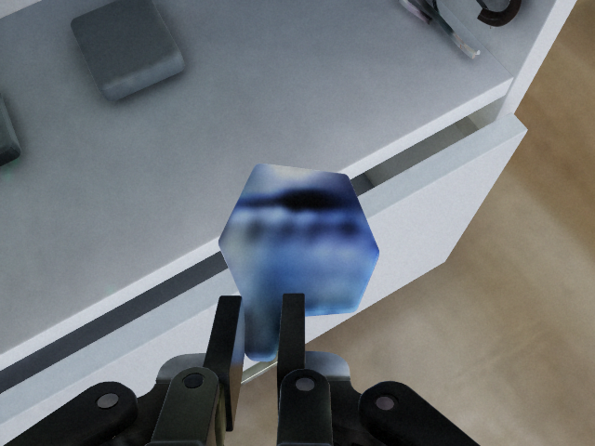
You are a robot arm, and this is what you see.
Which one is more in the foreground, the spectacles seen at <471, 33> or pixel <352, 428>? pixel <352, 428>
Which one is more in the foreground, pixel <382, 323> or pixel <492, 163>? pixel <492, 163>
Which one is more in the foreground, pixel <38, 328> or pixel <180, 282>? pixel <38, 328>
